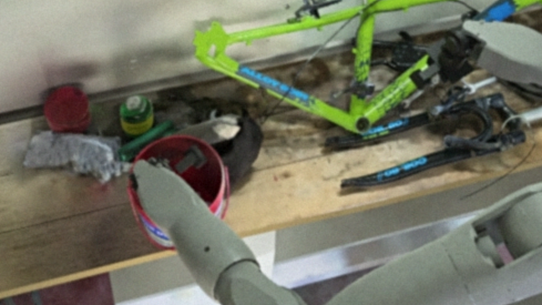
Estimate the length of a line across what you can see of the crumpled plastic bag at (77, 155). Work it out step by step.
Physical size: about 22.5 cm
Edge pixels: (27, 151), (119, 159)
Size in the image = sqrt((119 - 27)^2 + (159 - 151)^2) = 92 px
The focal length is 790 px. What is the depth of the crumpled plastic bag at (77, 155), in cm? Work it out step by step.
Distance = focal length * physical size / size in the image = 790 * 22.5 / 92 = 193.2 cm
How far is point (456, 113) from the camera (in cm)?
187.7
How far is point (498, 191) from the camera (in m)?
2.16
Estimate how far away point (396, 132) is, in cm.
189.2
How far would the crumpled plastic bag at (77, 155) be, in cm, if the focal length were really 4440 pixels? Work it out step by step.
Distance = focal length * physical size / size in the image = 4440 * 22.5 / 92 = 1085.9 cm
